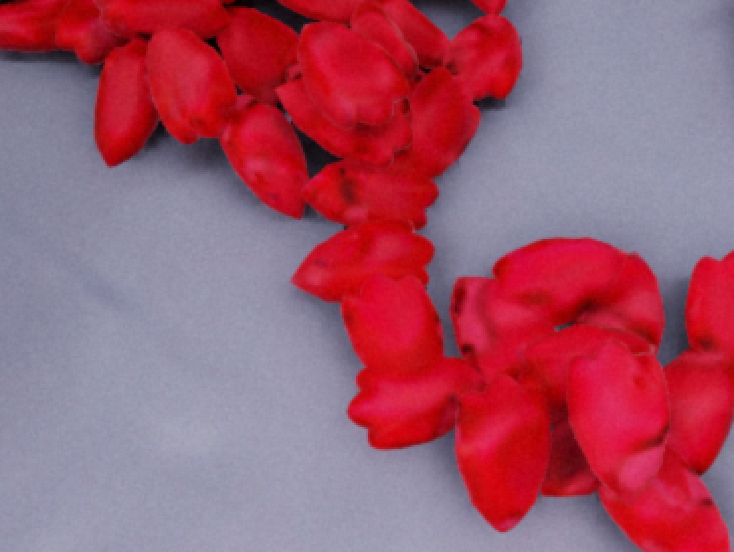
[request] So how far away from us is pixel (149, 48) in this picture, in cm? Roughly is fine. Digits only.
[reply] 13
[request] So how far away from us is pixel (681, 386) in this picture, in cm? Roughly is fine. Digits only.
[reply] 11
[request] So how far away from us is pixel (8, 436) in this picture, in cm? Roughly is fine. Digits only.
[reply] 12
